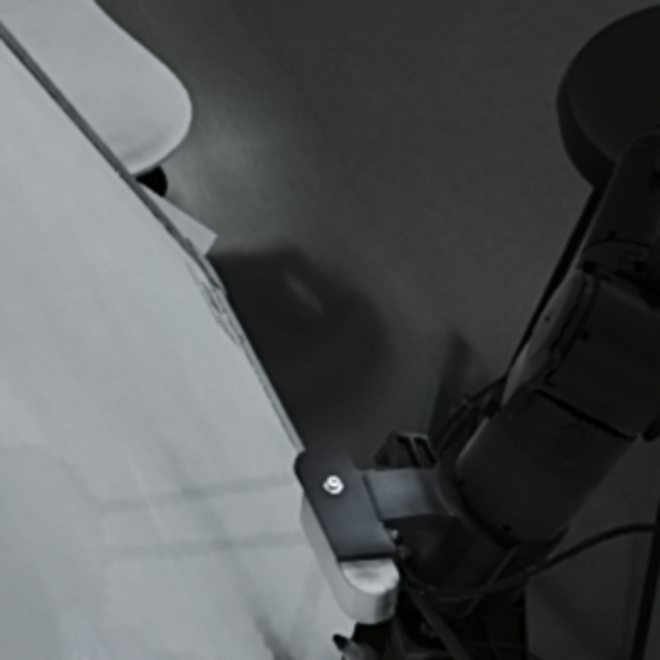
**What's the distance to the spot at pixel (393,648) from the camera position in metres? Tell me briefly.**
About 1.34 meters from the camera.

**What's the distance to the spot at pixel (24,574) from the camera position in metres? Tell me briefly.**
About 0.99 meters from the camera.

**What's the distance to the spot at pixel (132,408) from the camera position in metres? Tell me briefly.**
About 1.36 meters from the camera.

**What's the distance to the spot at pixel (170,253) from the camera position in metres? Tell me briefly.**
About 1.78 meters from the camera.

**What's the distance to the spot at pixel (96,616) from the camera position in metres? Tell me briefly.**
About 1.05 meters from the camera.

**What's the distance to the spot at pixel (512,219) from the camera position in metres? Tell me briefly.**
About 2.98 meters from the camera.

**In this picture, how far from the camera is the spot at pixel (306,391) in metres? Tell me briefly.**
Looks like 2.78 meters.

